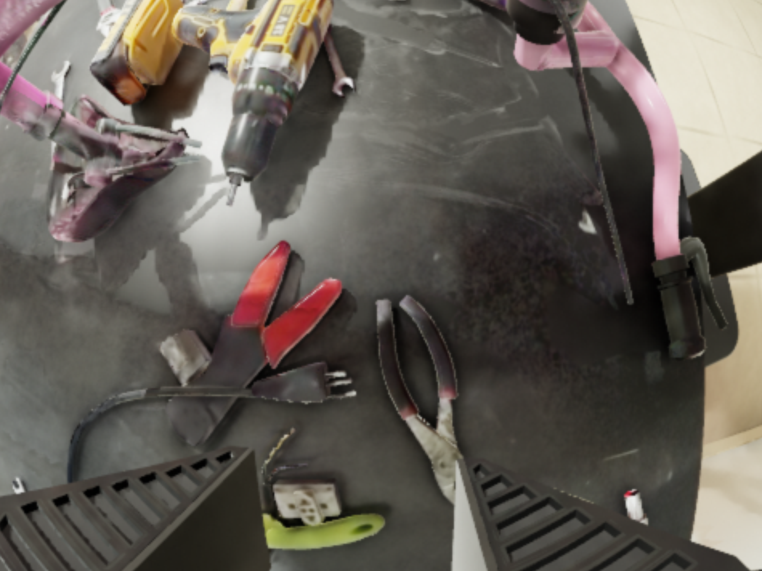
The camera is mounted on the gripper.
Operator: Determine the axial distance between the fingertips and the yellow cordless drill seen at (267, 84). Answer in a sentence.
Robot: Only counting the approach direction, the yellow cordless drill seen at (267, 84) is forward of the fingertip plane by 20.8 centimeters.
Operator: The yellow cordless drill seen at (267, 84): lateral and vertical shift needed to align the TCP? Answer in a sentence.
Robot: Relative to where the gripper currently aims, the yellow cordless drill seen at (267, 84) lies 10.4 centimeters left and 19.2 centimeters up.
Operator: What's the planar correction from the current tool axis to the spot at pixel (645, 498)? Answer in a sentence.
Robot: Getting the TCP in line with the spot at pixel (645, 498) takes 21.3 centimeters right and 15.4 centimeters down.
